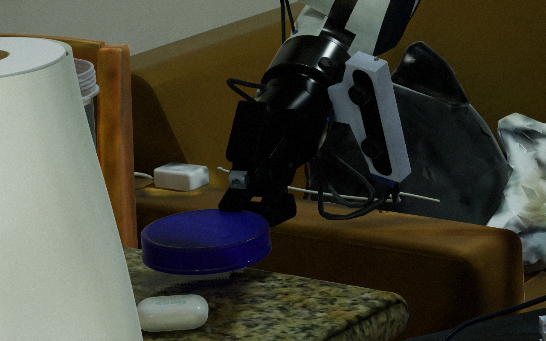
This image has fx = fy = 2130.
Please estimate how far the spot at pixel [481, 183] lies from the little white box at [163, 316]. (in m) 1.77 m
Find the distance between the spot at pixel [481, 183] and the camera. (in m) 3.45 m
Need depth of the spot at pixel [42, 164] from the camera. (in m) 1.44 m
What's the front-to-back distance from the spot at pixel [126, 132] to the spot at pixel [489, 195], relative to the camera, in m? 0.94 m
Find the distance between the little white box at [163, 316] and the camera. (in m) 1.74 m
how far away is the spot at pixel [316, 48] from the camera in this shot
(in m) 2.03 m
For this image, determine the depth of the spot at pixel [304, 123]. (in m) 1.98 m
How far away does the spot at pixel [152, 244] sit from the point where this was shot, in m? 1.84 m
